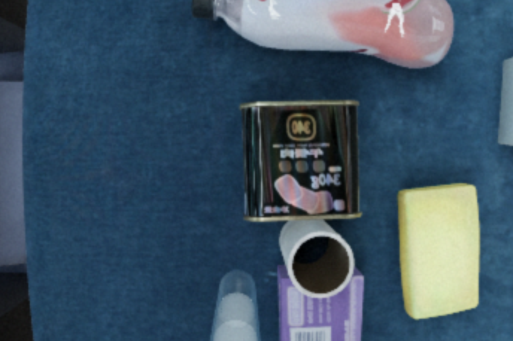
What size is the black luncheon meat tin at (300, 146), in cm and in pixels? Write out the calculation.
Real span ≈ 9.0 cm
Opposite edges: (299, 101), (302, 220)
Span in pixels = √((302 - 299)² + (220 - 101)²) = 119 px
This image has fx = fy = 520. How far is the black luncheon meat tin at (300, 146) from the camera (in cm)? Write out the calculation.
Distance = focal length × real span / span in pixels = 520 × 9.0 / 119 = 39.3 cm
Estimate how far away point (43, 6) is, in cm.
42.1
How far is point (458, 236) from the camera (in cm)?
41.5
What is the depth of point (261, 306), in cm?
45.9
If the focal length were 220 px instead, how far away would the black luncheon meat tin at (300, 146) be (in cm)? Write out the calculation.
Distance = focal length × real span / span in pixels = 220 × 9.0 / 119 = 16.6 cm
